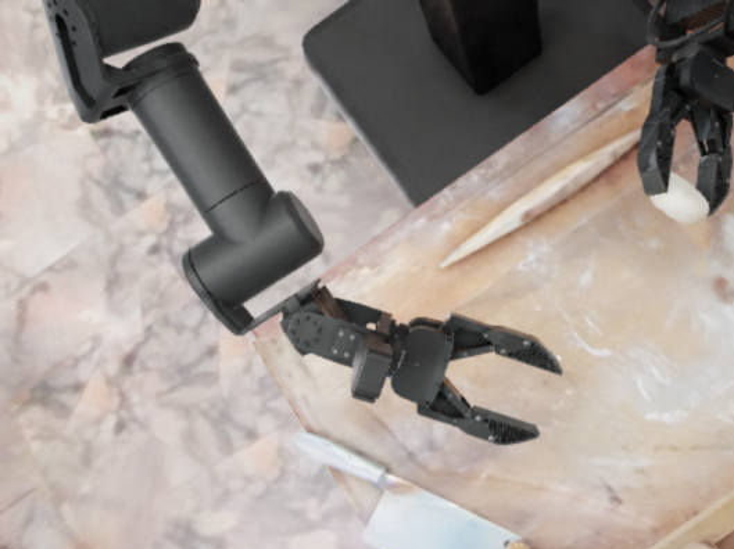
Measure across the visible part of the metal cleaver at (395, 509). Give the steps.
Actual size: about 8.8 cm
Opposite edges: (376, 548), (410, 482)
Size in pixels = sqrt((410 - 376)^2 + (548 - 482)^2) = 74 px
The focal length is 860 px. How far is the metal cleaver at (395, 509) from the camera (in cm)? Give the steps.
Distance = focal length * actual size / size in pixels = 860 * 8.8 / 74 = 102.3 cm
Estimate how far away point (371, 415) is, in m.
1.092
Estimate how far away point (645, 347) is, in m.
1.058
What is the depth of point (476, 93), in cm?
157.1
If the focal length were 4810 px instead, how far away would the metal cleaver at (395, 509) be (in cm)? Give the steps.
Distance = focal length * actual size / size in pixels = 4810 * 8.8 / 74 = 572.0 cm
